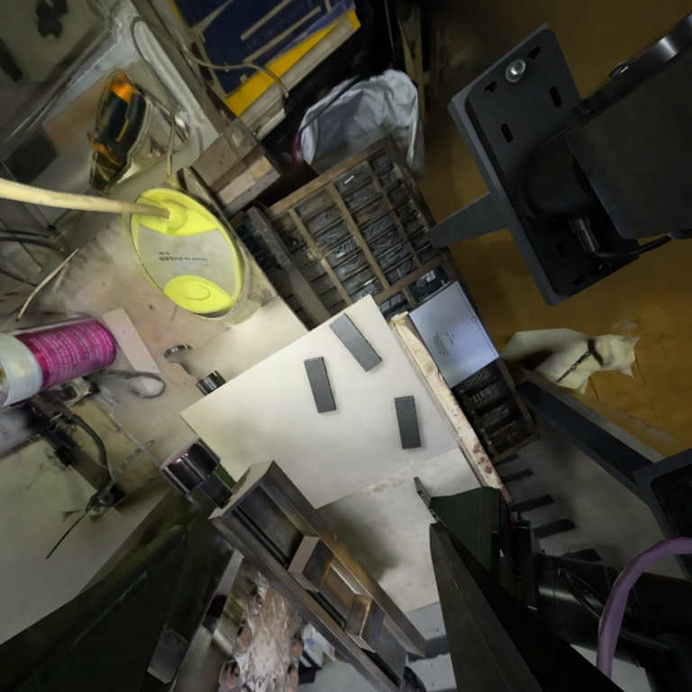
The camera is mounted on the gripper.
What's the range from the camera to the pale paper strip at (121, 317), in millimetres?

It's about 430 mm away.

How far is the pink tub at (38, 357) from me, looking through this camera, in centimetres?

34.2 cm or so.

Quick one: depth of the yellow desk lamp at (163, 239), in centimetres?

Estimated at 36.1 cm.

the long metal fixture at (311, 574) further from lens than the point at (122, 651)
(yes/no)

Yes.

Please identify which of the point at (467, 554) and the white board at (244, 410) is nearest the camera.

The point at (467, 554), by the look of it.

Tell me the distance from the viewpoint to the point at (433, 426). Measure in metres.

Somewhere near 0.319 m.

